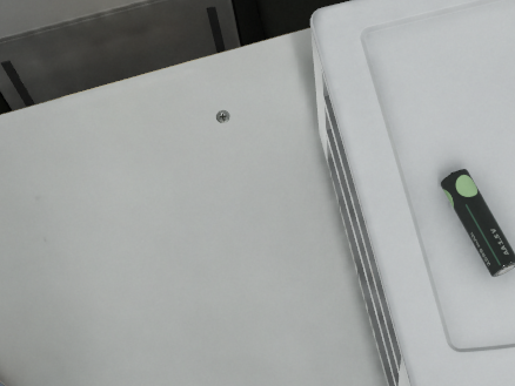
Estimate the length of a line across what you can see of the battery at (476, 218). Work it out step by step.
Real size ≈ 5.1 cm
Opposite edges: (451, 173), (507, 272)
Size in the image = sqrt((507 - 451)^2 + (272 - 173)^2) = 114 px
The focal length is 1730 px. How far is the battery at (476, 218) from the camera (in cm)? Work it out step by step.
Distance = focal length * real size / size in the image = 1730 * 5.1 / 114 = 77.4 cm
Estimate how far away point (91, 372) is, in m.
0.940
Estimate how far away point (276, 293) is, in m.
0.953
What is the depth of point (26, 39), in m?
1.473
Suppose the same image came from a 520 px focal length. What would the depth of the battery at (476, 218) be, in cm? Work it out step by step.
Distance = focal length * real size / size in the image = 520 * 5.1 / 114 = 23.3 cm
